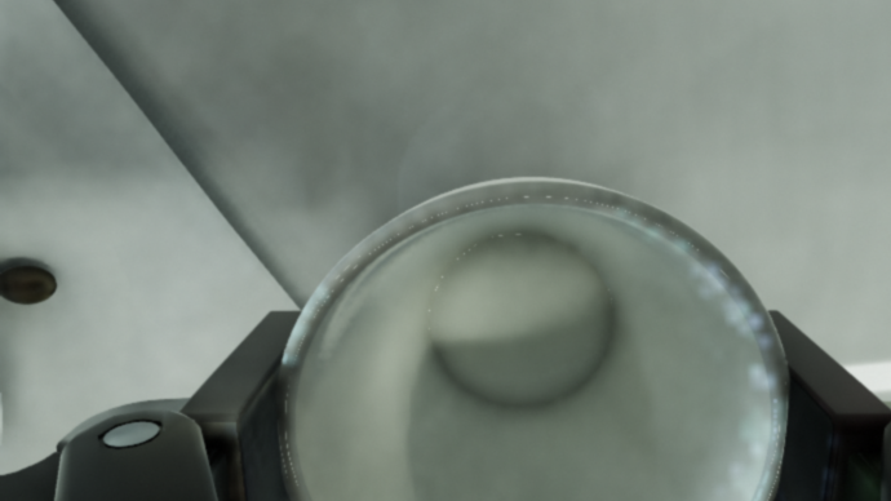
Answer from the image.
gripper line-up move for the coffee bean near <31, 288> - Left 9.7 centimetres, up 0.3 centimetres
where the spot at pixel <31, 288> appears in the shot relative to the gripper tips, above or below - Above
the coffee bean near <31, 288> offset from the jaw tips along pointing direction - 3.1 centimetres
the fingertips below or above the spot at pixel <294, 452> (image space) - Above
